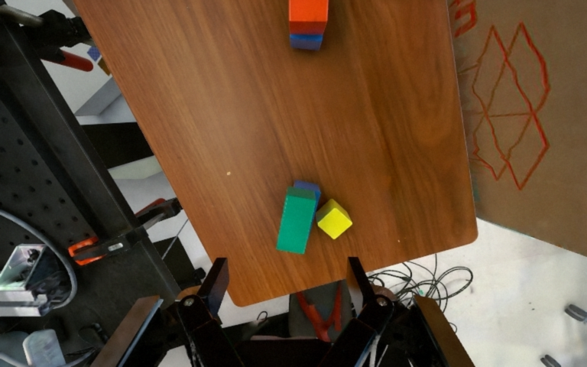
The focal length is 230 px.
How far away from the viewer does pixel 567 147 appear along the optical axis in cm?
18.5

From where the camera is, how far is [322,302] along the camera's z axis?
3.373 feet

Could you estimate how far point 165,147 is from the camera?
0.259 metres

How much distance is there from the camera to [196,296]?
0.121m

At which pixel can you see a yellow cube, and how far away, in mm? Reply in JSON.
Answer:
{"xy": [325, 218], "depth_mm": 247}

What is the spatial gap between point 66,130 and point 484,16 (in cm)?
45.4

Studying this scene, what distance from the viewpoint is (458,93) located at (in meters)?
0.237

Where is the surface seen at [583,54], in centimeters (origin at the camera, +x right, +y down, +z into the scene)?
(20.4, -9.0, 15.9)

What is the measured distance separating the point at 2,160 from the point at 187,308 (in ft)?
1.105

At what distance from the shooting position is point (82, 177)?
0.283 meters

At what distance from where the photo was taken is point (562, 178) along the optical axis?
195 mm

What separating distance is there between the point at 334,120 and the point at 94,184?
306mm

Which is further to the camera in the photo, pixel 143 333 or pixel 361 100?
pixel 361 100

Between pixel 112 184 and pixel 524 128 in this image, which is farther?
pixel 112 184

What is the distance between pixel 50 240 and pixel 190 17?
0.328 metres

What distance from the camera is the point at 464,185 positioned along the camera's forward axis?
265 mm

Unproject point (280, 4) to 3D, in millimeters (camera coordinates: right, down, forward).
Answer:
(-13, -172, 217)

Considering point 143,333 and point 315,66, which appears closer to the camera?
point 143,333
